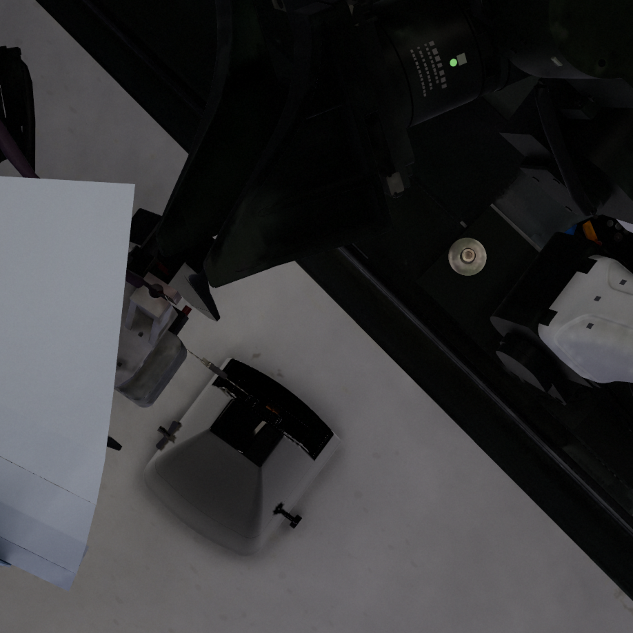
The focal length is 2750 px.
how far away is the black metronome at (255, 459) from the camera in this shot
[A] 0.73 metres
[B] 1.58 metres
[C] 1.07 metres
Answer:
[B]
I need to know which of the spot at pixel (74, 467) and the spot at pixel (309, 618) is farther from the camera.
[A] the spot at pixel (74, 467)
[B] the spot at pixel (309, 618)
Answer:
[B]
How far away from the viewer does the spot at pixel (418, 354) sit?
[A] 1.81 metres
[B] 0.93 metres
Answer:
[A]
